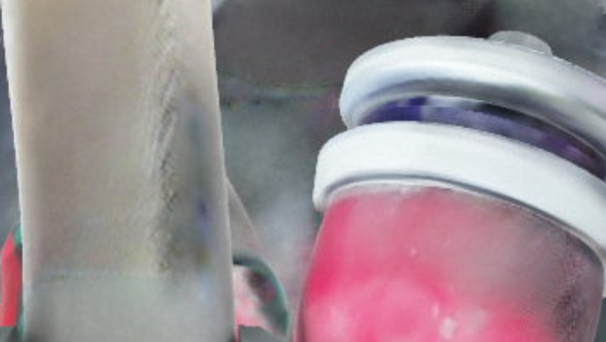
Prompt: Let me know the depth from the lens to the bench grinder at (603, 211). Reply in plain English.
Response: The distance between the camera and the bench grinder at (603, 211) comes out to 23.2 cm.

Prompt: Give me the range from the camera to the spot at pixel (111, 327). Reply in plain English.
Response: The distance between the lens and the spot at pixel (111, 327) is 11.2 cm.

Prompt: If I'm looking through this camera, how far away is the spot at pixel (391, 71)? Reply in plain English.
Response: The range from the camera to the spot at pixel (391, 71) is 24.2 cm.

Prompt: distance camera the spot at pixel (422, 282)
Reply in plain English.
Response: The z-distance from the camera to the spot at pixel (422, 282) is 22.4 cm.

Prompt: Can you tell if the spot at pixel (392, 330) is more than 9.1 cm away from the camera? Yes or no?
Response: Yes.

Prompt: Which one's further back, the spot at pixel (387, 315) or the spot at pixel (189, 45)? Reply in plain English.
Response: Comparing how far the spot at pixel (387, 315) and the spot at pixel (189, 45) are from the camera, the farther is the spot at pixel (387, 315).

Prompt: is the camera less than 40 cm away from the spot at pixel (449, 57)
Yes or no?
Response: Yes.

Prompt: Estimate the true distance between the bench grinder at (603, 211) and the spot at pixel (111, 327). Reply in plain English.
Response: Measured point to point, the bench grinder at (603, 211) and the spot at pixel (111, 327) are 13.4 cm apart.

